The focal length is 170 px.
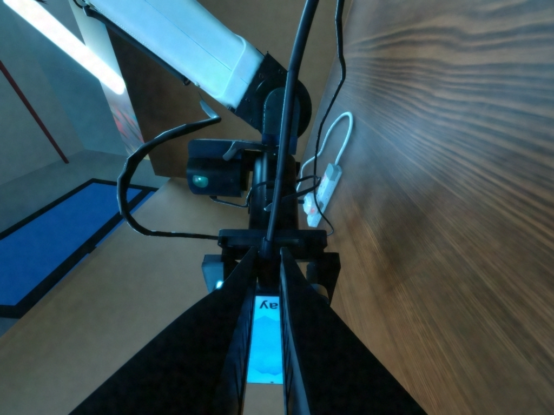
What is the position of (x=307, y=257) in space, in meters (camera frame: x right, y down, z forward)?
(0.025, 0.042, 0.141)

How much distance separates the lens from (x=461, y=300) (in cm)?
15.8

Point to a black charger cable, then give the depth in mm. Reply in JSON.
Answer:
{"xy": [289, 108], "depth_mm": 57}

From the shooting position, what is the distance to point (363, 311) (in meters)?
0.281

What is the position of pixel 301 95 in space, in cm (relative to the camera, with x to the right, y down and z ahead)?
(2.2, -10.3, 15.3)

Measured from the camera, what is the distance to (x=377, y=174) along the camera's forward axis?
0.298m

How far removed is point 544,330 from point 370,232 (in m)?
0.185

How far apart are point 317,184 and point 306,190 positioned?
0.072 ft

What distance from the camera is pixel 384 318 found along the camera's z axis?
23.8cm

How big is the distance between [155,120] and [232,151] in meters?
0.866

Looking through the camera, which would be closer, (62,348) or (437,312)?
(437,312)

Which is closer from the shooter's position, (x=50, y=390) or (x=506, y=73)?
(x=506, y=73)

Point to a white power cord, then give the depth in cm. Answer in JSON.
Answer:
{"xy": [328, 134], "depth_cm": 54.2}

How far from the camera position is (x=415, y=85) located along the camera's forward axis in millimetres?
247

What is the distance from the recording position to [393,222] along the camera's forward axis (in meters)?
0.248

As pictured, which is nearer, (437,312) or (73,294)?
(437,312)

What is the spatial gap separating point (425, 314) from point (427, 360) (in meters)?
0.045

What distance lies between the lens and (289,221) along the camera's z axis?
16.7 centimetres

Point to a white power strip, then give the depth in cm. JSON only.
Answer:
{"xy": [330, 179], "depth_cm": 43.8}

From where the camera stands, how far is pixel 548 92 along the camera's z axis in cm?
12.6
